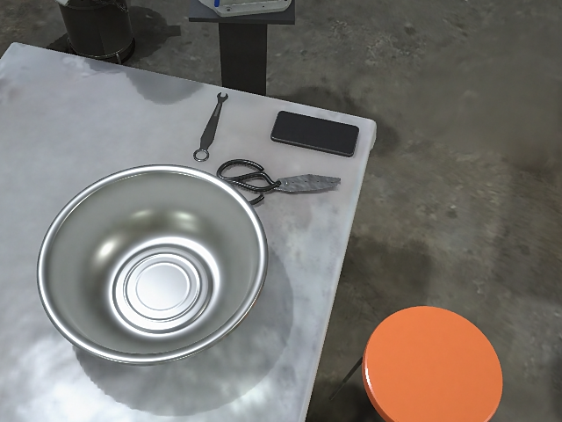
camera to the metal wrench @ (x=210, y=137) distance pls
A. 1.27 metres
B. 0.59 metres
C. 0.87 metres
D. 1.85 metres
A
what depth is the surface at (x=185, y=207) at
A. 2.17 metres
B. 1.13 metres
B
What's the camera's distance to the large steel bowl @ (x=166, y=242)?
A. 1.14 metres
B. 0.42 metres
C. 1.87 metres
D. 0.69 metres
A
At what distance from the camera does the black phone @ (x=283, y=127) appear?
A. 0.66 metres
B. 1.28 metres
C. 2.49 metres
B
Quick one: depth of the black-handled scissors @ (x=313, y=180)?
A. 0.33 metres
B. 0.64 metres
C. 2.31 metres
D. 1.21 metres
D
